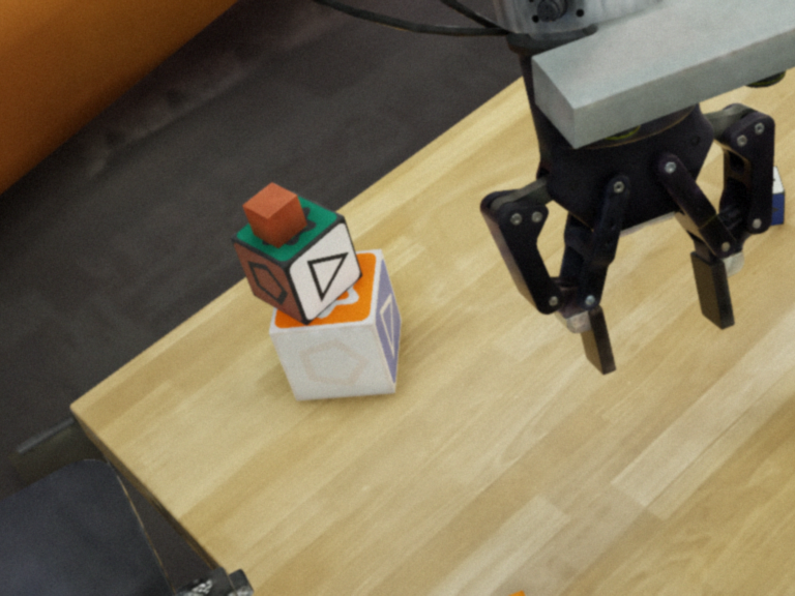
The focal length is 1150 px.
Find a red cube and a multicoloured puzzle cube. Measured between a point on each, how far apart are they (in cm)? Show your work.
Red cube: at (277, 215), depth ≈ 69.8 cm
Multicoloured puzzle cube: at (300, 288), depth ≈ 71.5 cm
Gap in the image plane ≈ 4.6 cm
Depth gap = 71.5 - 69.8 = 1.7 cm
Total distance = √(gap in the image plane² + depth gap²) = √(4.6² + 1.7²) = 4.9 cm
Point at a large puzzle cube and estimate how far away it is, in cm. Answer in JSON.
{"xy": [323, 347], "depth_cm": 74.4}
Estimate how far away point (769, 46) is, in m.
0.425
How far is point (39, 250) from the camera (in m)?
2.224
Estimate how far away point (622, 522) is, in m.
0.664
